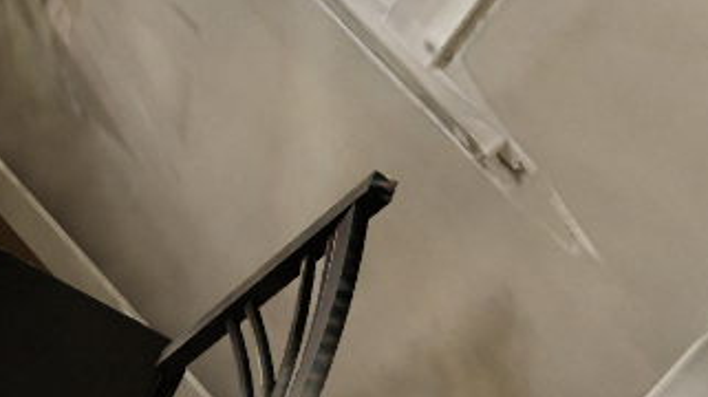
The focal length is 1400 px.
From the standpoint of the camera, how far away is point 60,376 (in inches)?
61.31

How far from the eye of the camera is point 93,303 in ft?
5.328

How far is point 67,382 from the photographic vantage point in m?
1.556

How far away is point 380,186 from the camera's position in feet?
4.322

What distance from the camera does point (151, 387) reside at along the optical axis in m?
1.597

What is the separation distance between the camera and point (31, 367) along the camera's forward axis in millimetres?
1549

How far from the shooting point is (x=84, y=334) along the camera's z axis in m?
1.598
